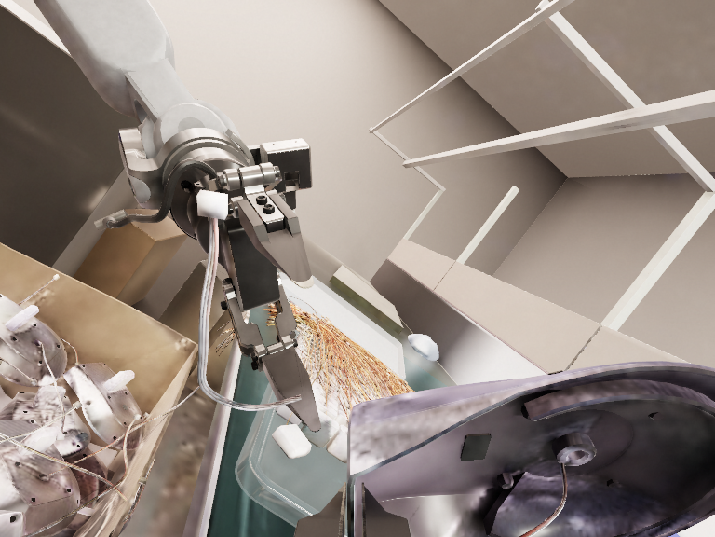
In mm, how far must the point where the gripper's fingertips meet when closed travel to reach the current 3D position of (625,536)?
110

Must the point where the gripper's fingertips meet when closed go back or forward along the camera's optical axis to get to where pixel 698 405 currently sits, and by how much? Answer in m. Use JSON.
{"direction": "back", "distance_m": 0.028}

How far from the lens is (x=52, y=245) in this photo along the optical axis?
3.970ft

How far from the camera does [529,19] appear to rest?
96.2cm

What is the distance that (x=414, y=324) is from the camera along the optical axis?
6.645 ft

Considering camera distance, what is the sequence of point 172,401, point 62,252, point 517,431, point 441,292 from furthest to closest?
point 441,292 > point 62,252 > point 172,401 > point 517,431

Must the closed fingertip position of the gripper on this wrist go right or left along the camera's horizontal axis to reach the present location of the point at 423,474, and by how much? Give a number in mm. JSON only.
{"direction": "right", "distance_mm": 26}

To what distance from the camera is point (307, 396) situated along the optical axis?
0.227m

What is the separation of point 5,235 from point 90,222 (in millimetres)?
211

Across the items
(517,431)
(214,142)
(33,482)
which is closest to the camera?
(517,431)

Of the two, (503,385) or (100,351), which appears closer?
(503,385)

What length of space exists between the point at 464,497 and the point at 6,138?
1.434m

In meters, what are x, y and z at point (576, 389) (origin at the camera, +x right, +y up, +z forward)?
(0.063, -0.035, 0.120)

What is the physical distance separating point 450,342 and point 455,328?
6.6cm

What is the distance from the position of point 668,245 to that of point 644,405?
1205 millimetres

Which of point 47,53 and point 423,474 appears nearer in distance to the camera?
point 423,474

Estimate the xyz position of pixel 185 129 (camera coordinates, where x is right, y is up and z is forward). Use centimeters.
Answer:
(-14.6, 11.8, 35.4)

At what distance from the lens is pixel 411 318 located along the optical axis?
210.4 cm

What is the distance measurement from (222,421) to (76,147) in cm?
114.3

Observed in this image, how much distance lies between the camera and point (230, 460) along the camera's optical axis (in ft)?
1.070

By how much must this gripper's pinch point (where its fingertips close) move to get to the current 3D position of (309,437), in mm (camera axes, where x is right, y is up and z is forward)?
(-47, -95, 277)

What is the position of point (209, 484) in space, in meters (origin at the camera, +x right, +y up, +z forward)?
(-0.103, -0.150, 0.290)

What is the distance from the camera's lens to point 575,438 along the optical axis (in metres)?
0.147

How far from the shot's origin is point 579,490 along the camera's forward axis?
16.6 centimetres

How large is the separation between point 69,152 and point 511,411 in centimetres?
138.3

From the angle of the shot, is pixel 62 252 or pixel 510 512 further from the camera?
pixel 62 252

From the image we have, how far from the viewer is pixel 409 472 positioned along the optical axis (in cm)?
15.6
